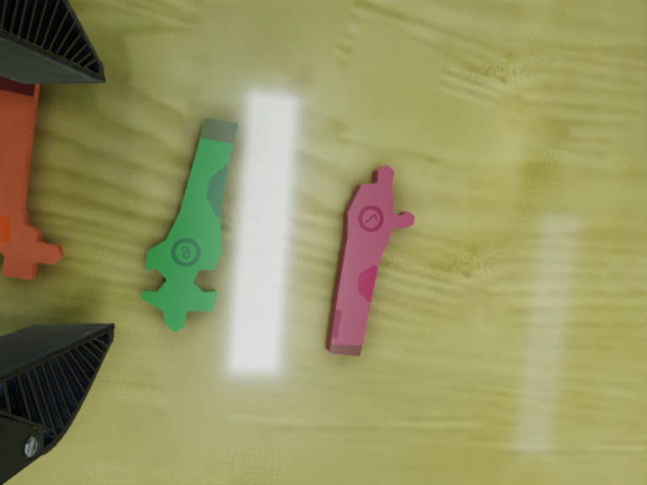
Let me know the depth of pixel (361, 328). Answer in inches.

9.6 in

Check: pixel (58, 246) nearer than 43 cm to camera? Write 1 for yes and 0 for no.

1

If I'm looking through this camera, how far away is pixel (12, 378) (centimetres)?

13.3 cm

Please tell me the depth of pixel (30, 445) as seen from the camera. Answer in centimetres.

13.7 cm

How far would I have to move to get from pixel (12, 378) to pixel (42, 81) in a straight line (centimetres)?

9.0 cm

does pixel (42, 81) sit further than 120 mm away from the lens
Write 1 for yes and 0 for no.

1

